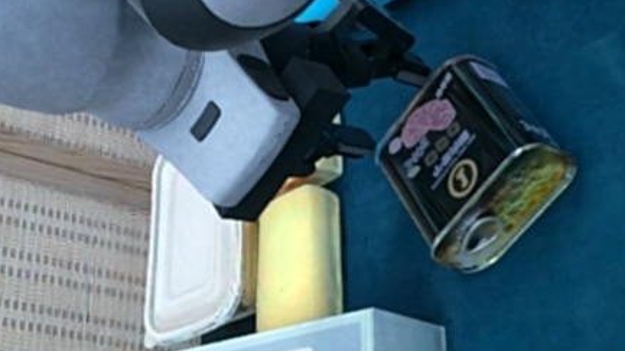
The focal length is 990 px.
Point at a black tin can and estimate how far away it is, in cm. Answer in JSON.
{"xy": [477, 135], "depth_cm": 58.4}
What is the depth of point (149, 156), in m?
1.355
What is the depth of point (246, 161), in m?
0.481
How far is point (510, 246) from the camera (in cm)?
60.4
